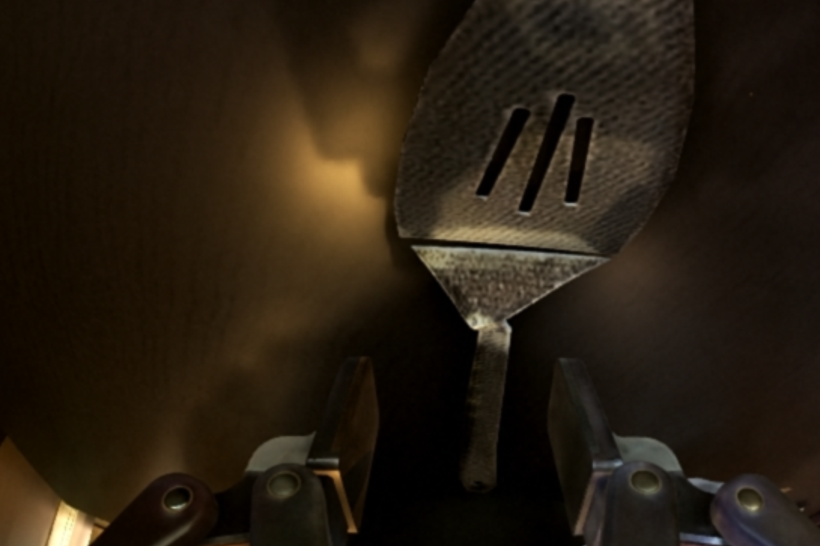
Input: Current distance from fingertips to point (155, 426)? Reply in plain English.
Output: Distance from the claw tips to point (155, 426) is estimated at 0.197 m.
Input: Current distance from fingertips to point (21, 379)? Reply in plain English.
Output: Distance from the claw tips to point (21, 379) is estimated at 0.273 m.
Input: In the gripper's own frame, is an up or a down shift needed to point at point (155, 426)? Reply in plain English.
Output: To aim directly at point (155, 426), the end effector must shift, in its own frame, down.
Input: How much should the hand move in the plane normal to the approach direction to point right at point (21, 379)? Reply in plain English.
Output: The sideways and vertical offset from the gripper's axis to point (21, 379) is 0.262 m to the left and 0.051 m down.
